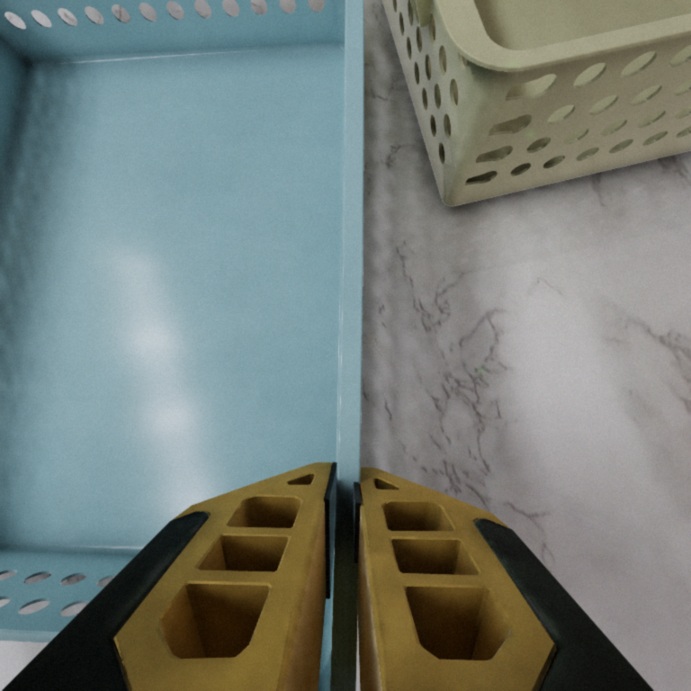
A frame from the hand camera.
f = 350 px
closest to lens, the surface at (339, 48) or the surface at (37, 440): surface at (37, 440)
the surface at (619, 425) depth from viewpoint (cm): 15.6
the surface at (677, 330) depth (cm): 16.1
the surface at (170, 507) camera distance (cm): 15.8
viewer distance to the surface at (36, 75) (cm): 20.4
